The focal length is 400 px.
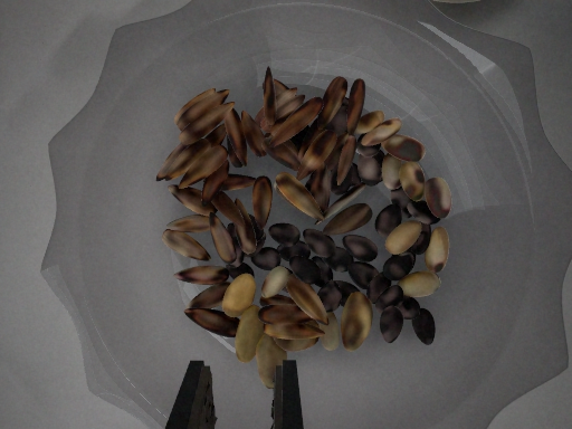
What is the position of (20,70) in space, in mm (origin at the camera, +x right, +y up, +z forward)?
(-138, 75, 208)

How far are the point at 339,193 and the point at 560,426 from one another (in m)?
0.135

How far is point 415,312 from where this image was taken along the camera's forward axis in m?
0.159

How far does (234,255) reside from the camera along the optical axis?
6.81 inches

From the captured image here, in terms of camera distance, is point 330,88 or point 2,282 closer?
point 330,88

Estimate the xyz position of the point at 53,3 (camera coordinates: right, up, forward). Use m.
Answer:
(-0.117, 0.106, 0.202)

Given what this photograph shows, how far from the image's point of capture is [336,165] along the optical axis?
166mm

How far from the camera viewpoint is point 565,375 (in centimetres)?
16.6

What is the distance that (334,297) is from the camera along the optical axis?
0.168 meters

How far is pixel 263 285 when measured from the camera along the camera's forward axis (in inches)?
6.94

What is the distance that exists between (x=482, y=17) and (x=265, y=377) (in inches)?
6.80

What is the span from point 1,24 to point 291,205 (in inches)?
7.16

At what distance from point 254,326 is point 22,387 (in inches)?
5.77

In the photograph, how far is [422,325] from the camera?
6.16 inches

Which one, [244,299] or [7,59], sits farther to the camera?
[7,59]

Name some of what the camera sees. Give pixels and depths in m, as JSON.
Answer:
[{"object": "brown broad bean", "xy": [358, 320], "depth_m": 0.164}, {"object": "beige oval seed", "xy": [392, 175], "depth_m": 0.159}, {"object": "small black seed", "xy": [422, 324], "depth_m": 0.157}]

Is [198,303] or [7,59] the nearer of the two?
[198,303]

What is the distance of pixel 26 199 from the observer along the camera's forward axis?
0.697 feet
